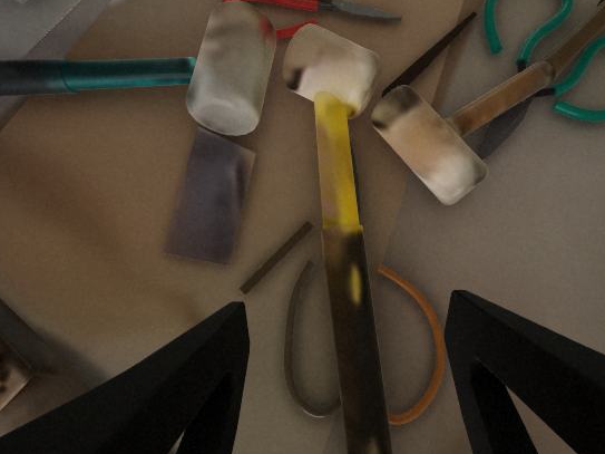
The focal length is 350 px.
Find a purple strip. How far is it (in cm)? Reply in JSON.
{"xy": [215, 179], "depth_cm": 25.1}
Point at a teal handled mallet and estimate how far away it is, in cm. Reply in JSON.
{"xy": [249, 41], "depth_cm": 23.3}
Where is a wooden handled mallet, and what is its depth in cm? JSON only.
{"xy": [459, 167], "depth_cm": 22.3}
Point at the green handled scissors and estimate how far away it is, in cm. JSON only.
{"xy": [499, 128], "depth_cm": 26.8}
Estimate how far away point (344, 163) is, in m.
0.23
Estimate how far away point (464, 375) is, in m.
0.07
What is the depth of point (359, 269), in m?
0.21
